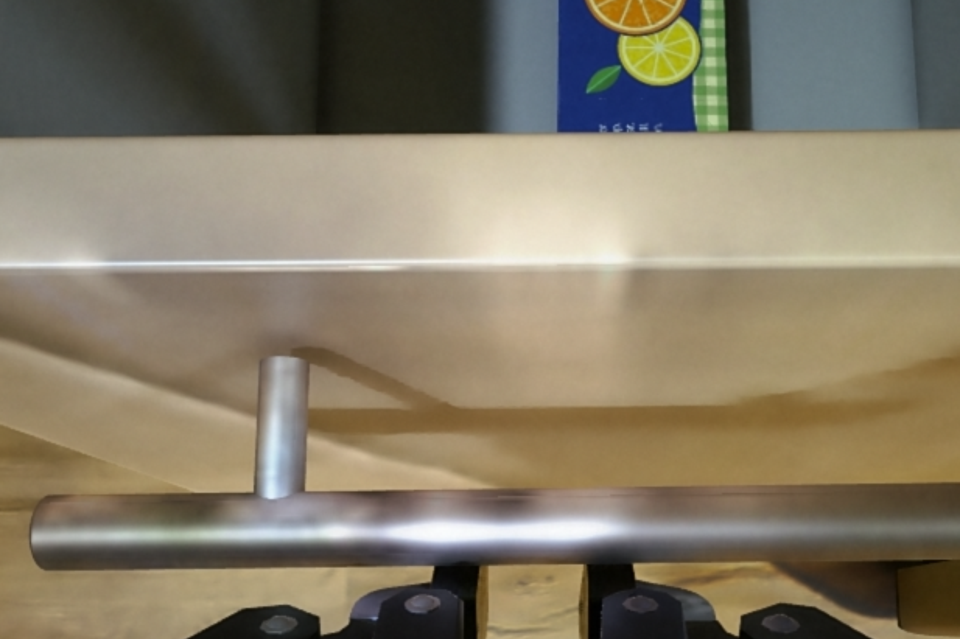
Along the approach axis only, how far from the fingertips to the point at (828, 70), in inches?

The point at (828, 70) is 11 inches ahead.

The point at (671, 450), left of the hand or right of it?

Right, that's it.

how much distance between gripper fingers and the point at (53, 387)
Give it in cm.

Close to 10 centimetres.

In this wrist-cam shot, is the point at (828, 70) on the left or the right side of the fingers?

Right, as far as I can tell.

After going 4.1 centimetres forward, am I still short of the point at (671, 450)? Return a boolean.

true

